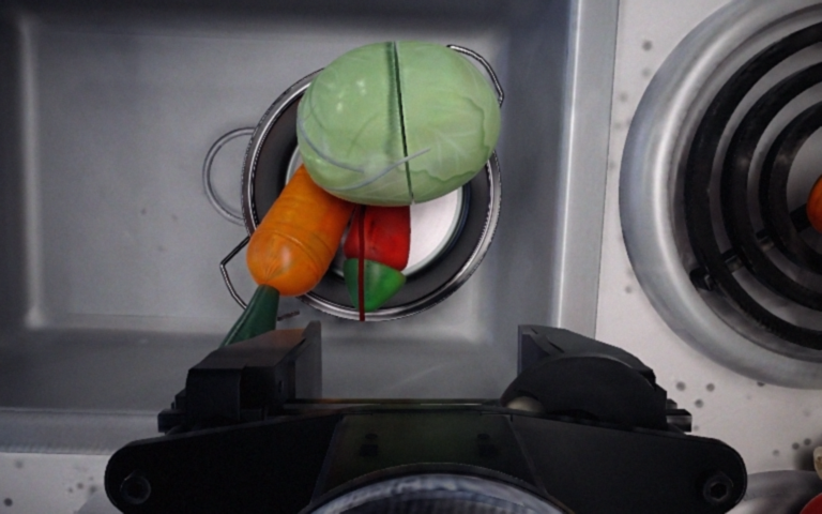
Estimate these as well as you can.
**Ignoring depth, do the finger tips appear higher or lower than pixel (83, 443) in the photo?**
Higher.

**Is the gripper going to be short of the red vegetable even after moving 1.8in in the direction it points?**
Yes.

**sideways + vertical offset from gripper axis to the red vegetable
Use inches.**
Left by 0.5in and up by 1.3in.

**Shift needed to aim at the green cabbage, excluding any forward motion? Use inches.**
Left by 0.2in and up by 3.0in.

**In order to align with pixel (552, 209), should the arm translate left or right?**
Right.

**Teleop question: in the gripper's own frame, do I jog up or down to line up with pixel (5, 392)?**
Down.

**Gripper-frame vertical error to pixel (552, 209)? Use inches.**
Up by 1.6in.

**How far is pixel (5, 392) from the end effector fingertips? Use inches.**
6.4in.

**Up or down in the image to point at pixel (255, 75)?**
Up.

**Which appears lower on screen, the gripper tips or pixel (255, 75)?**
The gripper tips.

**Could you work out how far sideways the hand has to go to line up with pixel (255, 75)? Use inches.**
Left by 2.7in.

